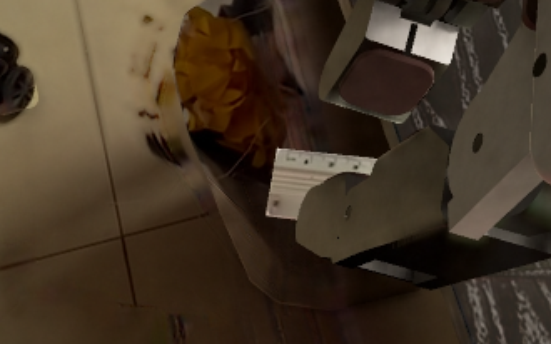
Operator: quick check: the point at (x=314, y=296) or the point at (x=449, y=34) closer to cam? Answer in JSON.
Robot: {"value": "point at (x=449, y=34)"}
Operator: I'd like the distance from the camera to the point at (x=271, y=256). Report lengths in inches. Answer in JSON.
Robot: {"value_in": 39.1}
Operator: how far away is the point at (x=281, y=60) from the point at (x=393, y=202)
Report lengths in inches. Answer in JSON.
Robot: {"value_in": 21.5}
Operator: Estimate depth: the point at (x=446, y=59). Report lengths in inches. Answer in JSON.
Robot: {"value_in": 13.6}
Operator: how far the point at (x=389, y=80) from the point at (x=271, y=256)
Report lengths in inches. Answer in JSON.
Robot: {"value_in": 25.8}
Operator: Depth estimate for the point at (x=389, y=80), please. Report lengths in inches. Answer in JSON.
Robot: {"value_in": 13.8}
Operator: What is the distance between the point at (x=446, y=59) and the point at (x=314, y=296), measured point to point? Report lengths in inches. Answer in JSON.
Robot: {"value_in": 30.5}
